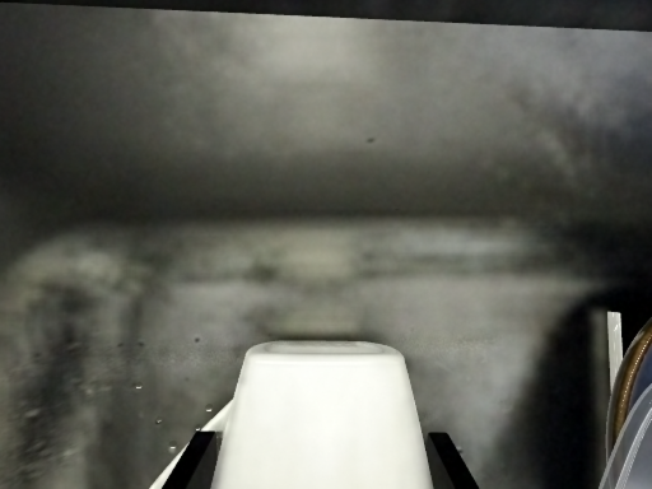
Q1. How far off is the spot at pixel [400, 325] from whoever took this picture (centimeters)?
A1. 15.7

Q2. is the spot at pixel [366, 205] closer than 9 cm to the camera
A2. No.

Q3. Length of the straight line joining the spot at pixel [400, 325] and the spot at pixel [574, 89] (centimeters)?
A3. 13.3

